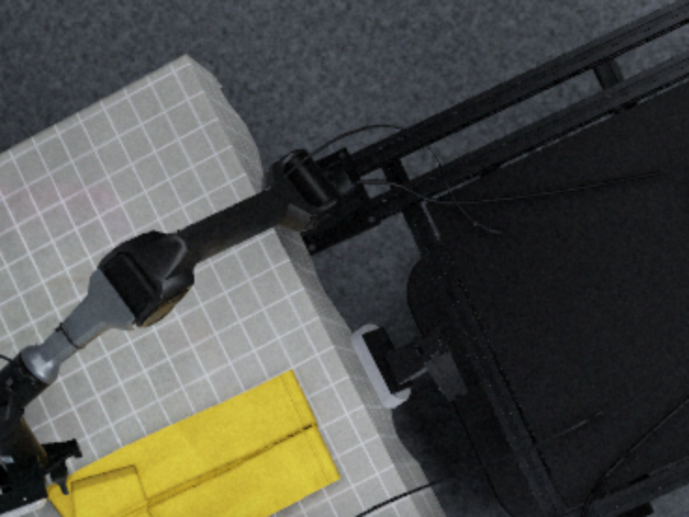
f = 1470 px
Input: Tell me the distance from the camera to point 303,258. Use feet. Roughly is fine. Don't use digits.
Output: Seven feet
Input: Which of point 189,21 and the yellow folded cloth at 219,489 is at the front, depth-wise?
Output: The yellow folded cloth at 219,489
Input: What distance is point 264,251 from the camera at in feet? Roughly is fine. Don't use digits.
Output: Seven feet
Input: Between point 370,103 and point 510,402, what's closest to the camera?
Output: Point 510,402
Input: What is the distance between the camera and point 40,153 in feet? Roughly is fine. Don't use digits.
Output: Seven feet
Input: Point 25,478 — depth in feet? Roughly is fine. Don't use digits.
Output: Six feet
Input: Distance from point 40,153 to the yellow folded cloth at 219,489 in feet? Roughly is fine. Don't use digits.
Output: Two feet
